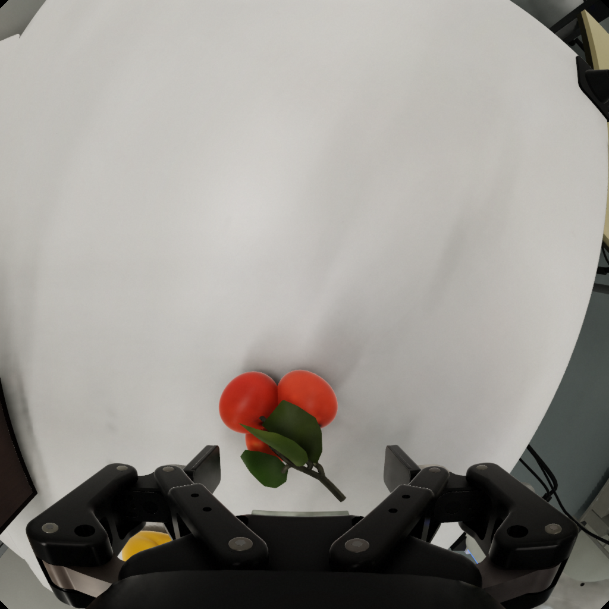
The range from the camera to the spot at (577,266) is 207mm.
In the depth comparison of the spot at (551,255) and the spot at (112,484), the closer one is the spot at (112,484).
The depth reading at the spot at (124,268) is 197mm.
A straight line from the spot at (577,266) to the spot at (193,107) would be 385mm long.
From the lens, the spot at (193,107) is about 179mm away.
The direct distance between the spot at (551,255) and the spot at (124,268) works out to 373mm.
